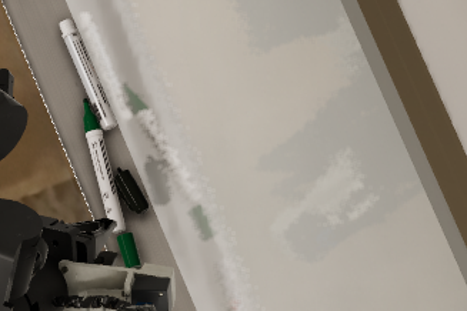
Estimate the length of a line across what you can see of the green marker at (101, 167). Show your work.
Physical size ~ 13.1 cm
Opposite edges: (85, 98), (118, 232)
Apparent size = sqrt((118 - 85)**2 + (232 - 98)**2) = 138 px
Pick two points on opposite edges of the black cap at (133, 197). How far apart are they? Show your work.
Physical size ~ 4.9 cm
Opposite edges: (117, 168), (142, 213)
Apparent size = sqrt((142 - 117)**2 + (213 - 168)**2) = 51 px
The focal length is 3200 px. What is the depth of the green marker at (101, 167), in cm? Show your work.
Depth = focal length * physical size / apparent size = 3200 * 13.1 / 138 = 303.8 cm
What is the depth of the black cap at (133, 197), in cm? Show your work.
Depth = focal length * physical size / apparent size = 3200 * 4.9 / 51 = 307.5 cm
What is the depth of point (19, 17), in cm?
297.7
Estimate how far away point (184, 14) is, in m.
2.27
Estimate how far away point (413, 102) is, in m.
1.70
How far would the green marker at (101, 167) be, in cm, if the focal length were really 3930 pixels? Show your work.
Depth = focal length * physical size / apparent size = 3930 * 13.1 / 138 = 373.1 cm
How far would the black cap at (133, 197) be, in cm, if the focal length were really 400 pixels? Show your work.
Depth = focal length * physical size / apparent size = 400 * 4.9 / 51 = 38.4 cm
